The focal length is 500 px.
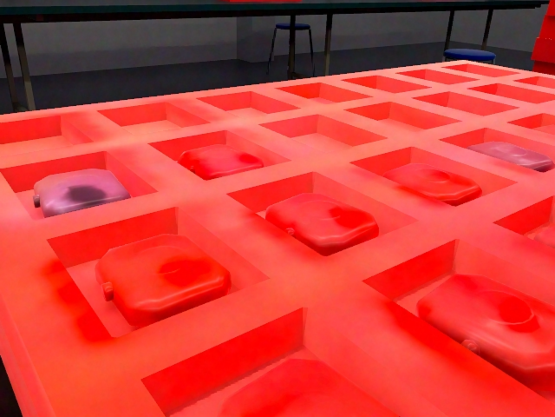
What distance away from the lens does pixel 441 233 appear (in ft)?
0.592

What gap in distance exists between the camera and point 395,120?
0.364m

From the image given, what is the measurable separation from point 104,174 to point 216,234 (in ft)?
0.271

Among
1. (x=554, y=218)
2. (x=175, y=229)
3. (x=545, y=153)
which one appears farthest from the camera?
(x=545, y=153)

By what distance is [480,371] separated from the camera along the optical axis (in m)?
0.118

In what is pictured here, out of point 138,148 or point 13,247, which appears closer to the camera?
point 13,247

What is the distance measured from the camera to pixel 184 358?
0.119 m

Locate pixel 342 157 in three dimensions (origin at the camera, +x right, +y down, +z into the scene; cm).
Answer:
(3.3, -2.5, 25.1)

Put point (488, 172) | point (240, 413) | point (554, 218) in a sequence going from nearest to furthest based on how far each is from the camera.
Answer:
point (240, 413) → point (554, 218) → point (488, 172)

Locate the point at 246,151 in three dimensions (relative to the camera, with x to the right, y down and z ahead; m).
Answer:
(-0.017, -0.031, 0.275)

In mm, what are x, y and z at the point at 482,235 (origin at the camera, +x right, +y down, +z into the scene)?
(73, 10, 180)

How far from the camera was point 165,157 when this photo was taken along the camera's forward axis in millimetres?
243

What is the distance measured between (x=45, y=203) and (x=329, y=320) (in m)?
0.130

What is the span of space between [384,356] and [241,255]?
0.059 meters

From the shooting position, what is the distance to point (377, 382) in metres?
0.121

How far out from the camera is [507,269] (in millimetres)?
164

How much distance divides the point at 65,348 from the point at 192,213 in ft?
0.255

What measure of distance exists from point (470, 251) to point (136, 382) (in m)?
0.119

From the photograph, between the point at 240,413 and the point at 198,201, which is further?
the point at 198,201

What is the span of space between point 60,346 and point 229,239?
0.066 metres

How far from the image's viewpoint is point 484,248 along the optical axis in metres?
0.172

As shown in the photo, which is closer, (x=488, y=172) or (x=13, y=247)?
(x=13, y=247)

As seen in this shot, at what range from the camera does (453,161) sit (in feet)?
0.830
